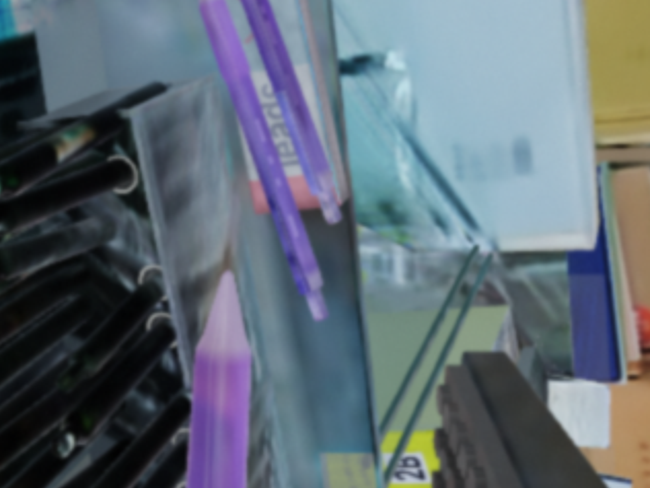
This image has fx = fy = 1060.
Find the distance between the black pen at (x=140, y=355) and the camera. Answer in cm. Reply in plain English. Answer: 35.3 cm from the camera.
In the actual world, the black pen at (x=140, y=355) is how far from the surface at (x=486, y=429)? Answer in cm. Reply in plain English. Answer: Somewhere around 26.1 cm.
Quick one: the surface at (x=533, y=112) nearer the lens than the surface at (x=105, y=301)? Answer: nope
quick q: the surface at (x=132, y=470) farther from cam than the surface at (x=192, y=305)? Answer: nope
